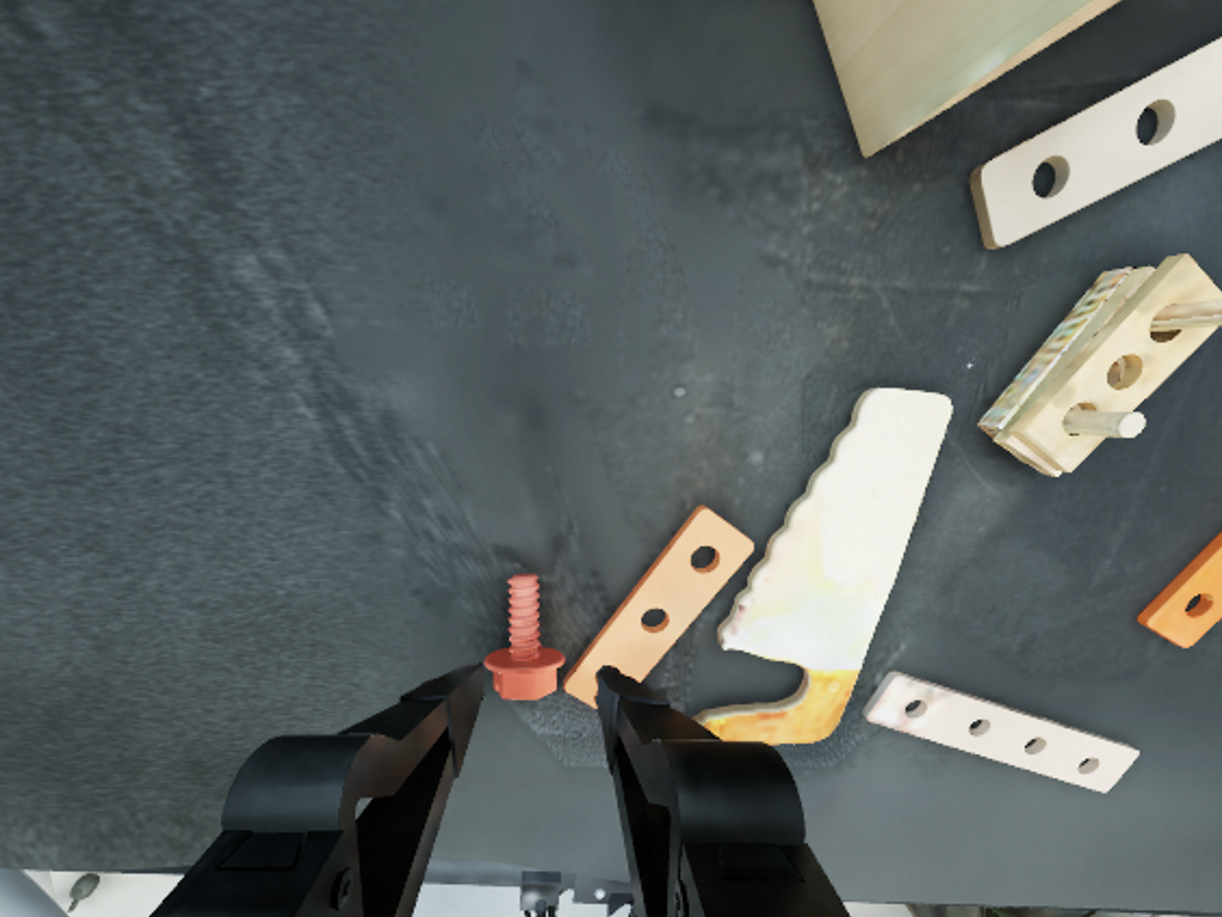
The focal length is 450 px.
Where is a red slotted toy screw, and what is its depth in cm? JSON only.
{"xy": [516, 664], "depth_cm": 18.7}
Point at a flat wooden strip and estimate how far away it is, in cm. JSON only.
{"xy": [1097, 144], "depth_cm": 15.6}
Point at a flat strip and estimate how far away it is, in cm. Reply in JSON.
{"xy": [677, 582], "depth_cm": 20.1}
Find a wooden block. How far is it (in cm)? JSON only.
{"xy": [1086, 371], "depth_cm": 16.4}
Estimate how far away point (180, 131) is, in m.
0.154
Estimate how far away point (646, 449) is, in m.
0.190
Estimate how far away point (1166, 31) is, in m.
0.152
